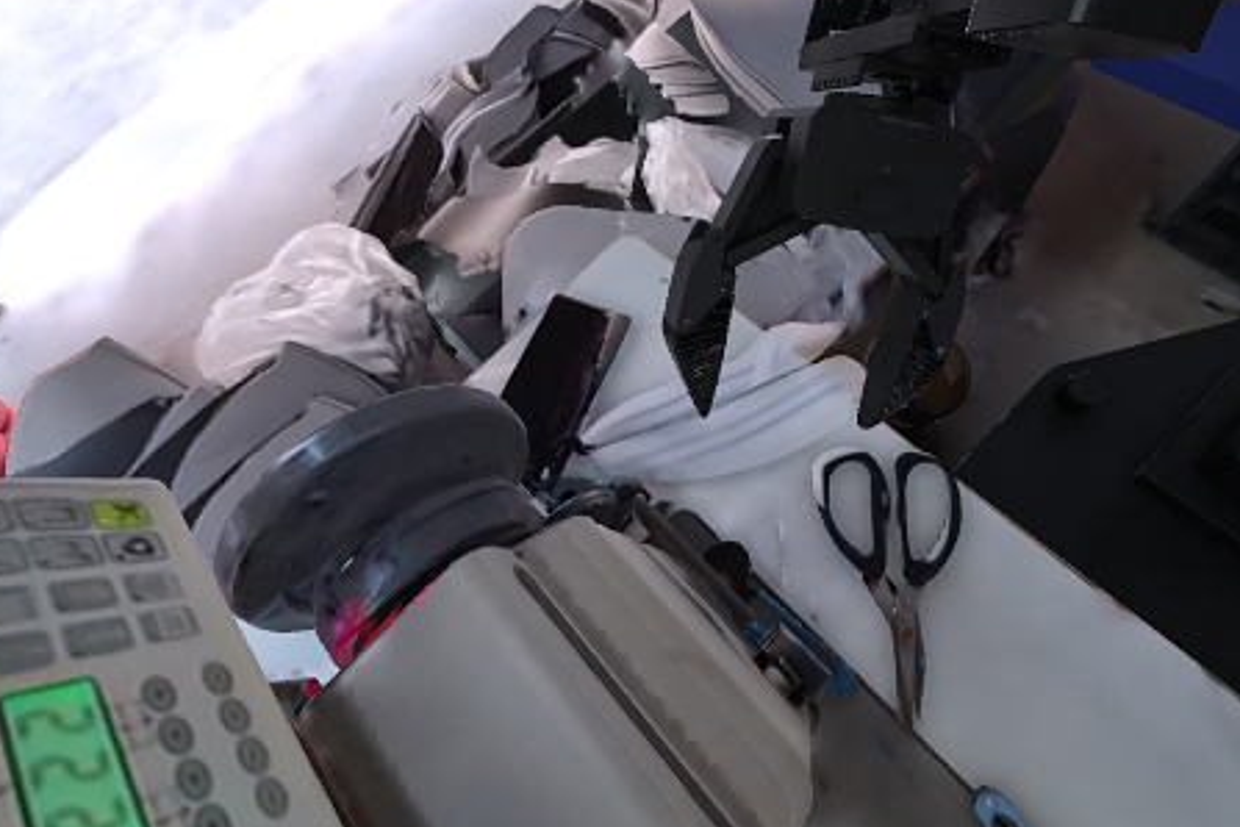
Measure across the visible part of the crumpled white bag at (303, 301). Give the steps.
Physical span ≈ 29.1 cm
Edges: (219, 298), (427, 307)
Apparent span = √((427 − 219)² + (307 − 298)²) = 208 px
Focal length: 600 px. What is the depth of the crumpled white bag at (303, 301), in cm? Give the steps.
Depth = focal length × physical span ÷ apparent span = 600 × 29.1 ÷ 208 = 83.9 cm
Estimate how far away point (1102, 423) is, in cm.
85.5
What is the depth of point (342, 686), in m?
0.195
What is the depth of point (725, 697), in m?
0.211
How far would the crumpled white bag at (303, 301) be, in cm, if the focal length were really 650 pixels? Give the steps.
Depth = focal length × physical span ÷ apparent span = 650 × 29.1 ÷ 208 = 90.9 cm
